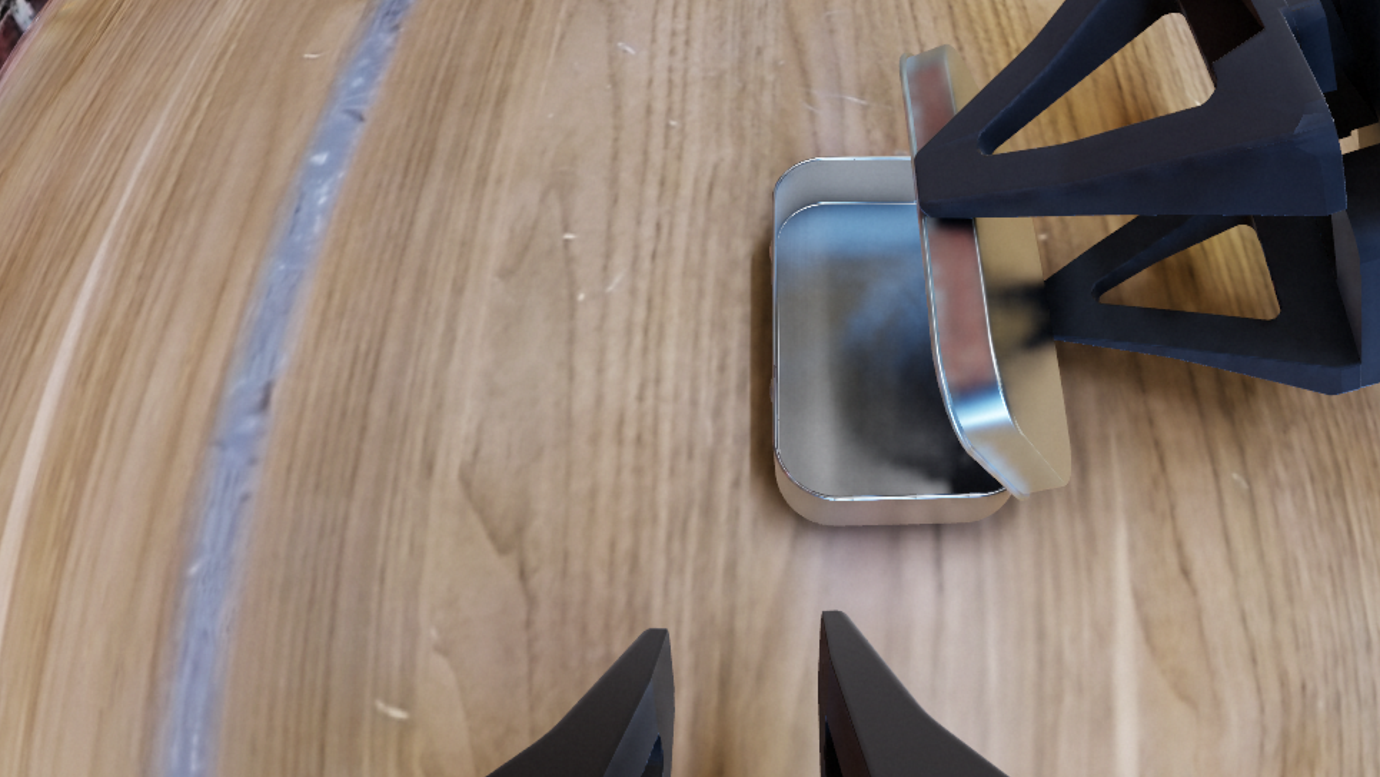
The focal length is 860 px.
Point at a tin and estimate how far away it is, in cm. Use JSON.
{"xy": [920, 335], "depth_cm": 22.1}
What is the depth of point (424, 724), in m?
0.190
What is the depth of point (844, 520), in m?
0.197
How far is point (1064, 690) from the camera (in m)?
0.191
